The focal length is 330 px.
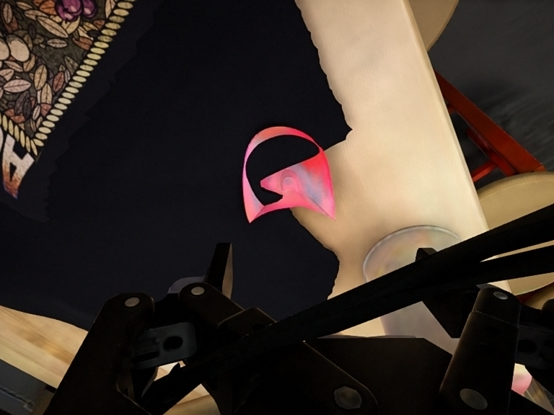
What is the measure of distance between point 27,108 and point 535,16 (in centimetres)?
135.5

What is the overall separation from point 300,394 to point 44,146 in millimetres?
250

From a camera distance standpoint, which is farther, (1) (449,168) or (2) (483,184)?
(2) (483,184)

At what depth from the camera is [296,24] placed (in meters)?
0.197

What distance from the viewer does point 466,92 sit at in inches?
45.56

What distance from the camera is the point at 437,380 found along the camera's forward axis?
7.8cm

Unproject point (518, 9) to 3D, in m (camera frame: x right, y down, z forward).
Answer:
(0.735, -0.606, 1.015)

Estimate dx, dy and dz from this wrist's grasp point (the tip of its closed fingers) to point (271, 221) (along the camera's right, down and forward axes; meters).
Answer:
(-0.026, -0.010, 0.119)

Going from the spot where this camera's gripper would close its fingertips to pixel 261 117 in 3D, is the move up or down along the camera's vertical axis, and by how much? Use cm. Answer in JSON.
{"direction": "up", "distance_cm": 8.3}

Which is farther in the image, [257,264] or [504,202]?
[504,202]

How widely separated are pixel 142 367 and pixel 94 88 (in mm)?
193

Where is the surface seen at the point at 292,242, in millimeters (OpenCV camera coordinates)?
(14, 32, 302)

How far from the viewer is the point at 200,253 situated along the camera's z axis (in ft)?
1.043

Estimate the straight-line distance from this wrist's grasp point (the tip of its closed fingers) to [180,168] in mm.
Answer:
130

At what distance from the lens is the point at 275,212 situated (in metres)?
0.276

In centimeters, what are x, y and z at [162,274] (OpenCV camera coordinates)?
(-11.5, 6.8, 33.6)

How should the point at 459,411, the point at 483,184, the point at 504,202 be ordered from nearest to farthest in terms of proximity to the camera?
the point at 459,411 → the point at 504,202 → the point at 483,184

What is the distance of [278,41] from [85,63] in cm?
12.6

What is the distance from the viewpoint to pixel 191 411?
0.511 meters

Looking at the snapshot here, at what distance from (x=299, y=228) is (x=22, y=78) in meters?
0.229

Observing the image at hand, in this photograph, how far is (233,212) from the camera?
285mm

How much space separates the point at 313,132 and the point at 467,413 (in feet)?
0.621

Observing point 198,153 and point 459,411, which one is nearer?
point 459,411

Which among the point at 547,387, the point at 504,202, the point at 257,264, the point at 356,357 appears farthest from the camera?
the point at 504,202

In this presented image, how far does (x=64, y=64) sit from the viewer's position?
0.714 feet

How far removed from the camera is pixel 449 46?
1.079 m

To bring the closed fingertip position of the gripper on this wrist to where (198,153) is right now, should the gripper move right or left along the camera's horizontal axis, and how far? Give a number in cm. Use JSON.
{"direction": "left", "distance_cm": 7.8}
